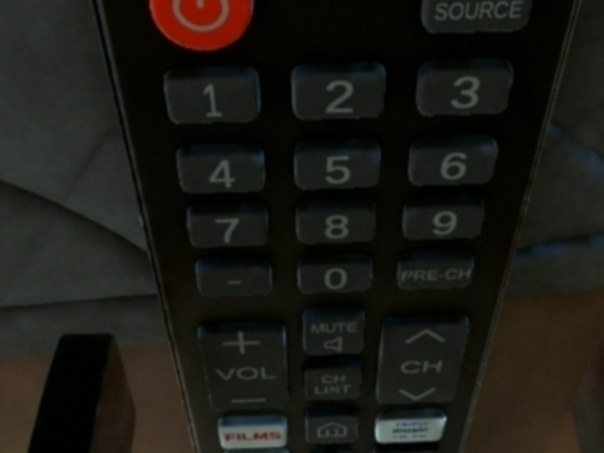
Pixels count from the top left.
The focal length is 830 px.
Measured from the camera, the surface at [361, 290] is 0.099 m away.
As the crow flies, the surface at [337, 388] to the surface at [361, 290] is 0.022 m.
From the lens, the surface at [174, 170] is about 0.086 m away.
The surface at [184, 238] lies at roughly 0.094 m from the camera.
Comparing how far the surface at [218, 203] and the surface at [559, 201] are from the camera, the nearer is the surface at [218, 203].
